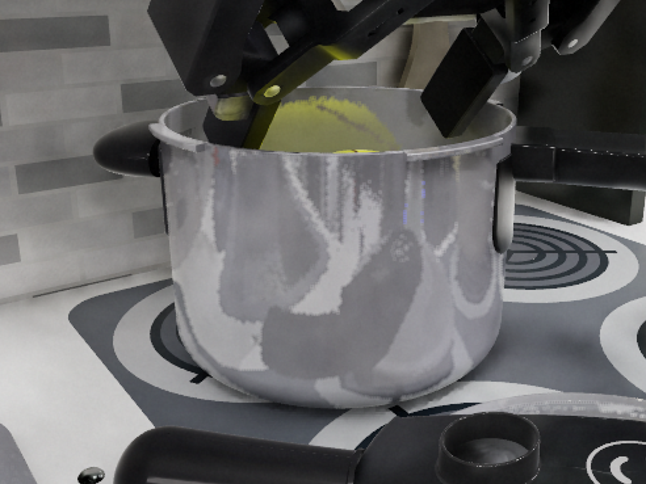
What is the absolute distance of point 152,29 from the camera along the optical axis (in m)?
0.334

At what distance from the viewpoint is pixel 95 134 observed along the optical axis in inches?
13.15

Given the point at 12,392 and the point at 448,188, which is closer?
the point at 448,188

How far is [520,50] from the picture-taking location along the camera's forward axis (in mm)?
247

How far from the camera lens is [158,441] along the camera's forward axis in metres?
0.210

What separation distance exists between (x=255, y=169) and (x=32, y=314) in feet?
0.494

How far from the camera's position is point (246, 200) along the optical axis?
0.741ft

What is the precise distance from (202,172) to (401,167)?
0.058 m

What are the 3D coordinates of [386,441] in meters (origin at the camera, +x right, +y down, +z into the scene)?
(0.017, 0.052, 0.208)

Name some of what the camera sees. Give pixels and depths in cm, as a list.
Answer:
- grey pot (282, 260): 22.8 cm

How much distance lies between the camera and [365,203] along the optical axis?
0.721 feet

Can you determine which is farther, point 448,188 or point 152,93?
point 152,93

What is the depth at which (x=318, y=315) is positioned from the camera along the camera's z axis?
0.761ft

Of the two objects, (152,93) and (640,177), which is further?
(152,93)

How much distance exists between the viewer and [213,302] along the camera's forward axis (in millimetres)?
247

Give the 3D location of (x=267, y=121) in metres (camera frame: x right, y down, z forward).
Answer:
(-0.016, -0.034, 0.225)

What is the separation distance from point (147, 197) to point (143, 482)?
173 millimetres

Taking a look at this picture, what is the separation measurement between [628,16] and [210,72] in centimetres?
27.9
